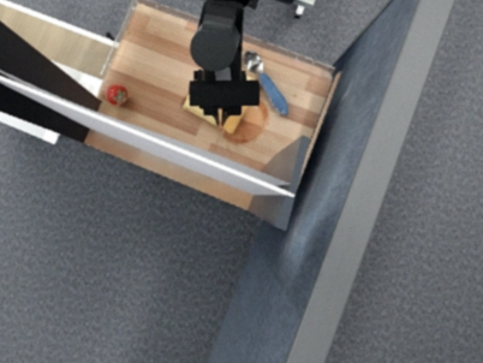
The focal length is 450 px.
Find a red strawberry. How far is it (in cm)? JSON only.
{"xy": [114, 90], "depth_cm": 81.1}
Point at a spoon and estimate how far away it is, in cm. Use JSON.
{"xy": [252, 59], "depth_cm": 83.9}
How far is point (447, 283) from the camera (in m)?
1.32
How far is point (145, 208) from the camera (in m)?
1.42
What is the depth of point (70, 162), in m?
1.46
